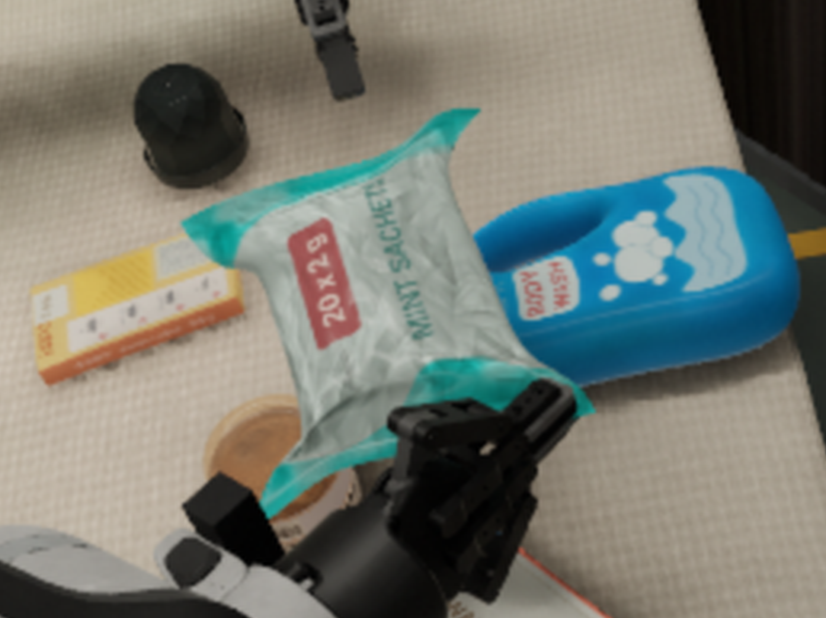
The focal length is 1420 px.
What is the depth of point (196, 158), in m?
1.047
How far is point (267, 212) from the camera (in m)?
0.804
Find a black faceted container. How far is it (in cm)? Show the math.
Location: (184, 104)
Edge pixels: (158, 67), (209, 169)
Span in pixels = sqrt((209 - 158)^2 + (169 - 67)^2) = 114 px
True span ≈ 8.1 cm
Distance = focal length * true span / span in pixels = 1420 * 8.1 / 114 = 100.9 cm
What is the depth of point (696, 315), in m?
0.852
